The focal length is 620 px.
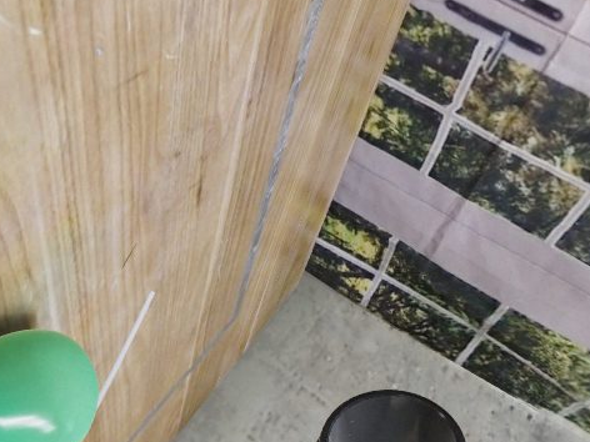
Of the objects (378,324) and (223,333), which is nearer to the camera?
(223,333)

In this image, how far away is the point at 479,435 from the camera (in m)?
1.086

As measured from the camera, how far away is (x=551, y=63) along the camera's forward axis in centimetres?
65.7

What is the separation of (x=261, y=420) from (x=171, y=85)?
77.6cm

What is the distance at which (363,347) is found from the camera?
1141mm

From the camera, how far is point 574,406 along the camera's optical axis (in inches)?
40.80

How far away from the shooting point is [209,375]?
92.9 centimetres

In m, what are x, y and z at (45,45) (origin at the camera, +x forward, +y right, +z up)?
(0.252, -0.096, 0.070)

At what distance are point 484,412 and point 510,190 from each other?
1.633 feet

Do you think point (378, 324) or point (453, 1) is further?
point (378, 324)

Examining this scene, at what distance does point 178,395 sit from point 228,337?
0.105m

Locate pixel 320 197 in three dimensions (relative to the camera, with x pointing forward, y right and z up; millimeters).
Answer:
(901, 40, 35)

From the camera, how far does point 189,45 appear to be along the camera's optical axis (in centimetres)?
34.2

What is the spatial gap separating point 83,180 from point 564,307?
76.2cm

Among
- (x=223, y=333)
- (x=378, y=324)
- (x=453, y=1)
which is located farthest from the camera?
(x=378, y=324)

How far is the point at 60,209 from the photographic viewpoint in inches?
13.08

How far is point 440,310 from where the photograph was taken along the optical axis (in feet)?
3.514

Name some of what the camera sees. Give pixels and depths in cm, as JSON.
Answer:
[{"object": "green toy apple", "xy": [54, 383], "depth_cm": 31.7}]
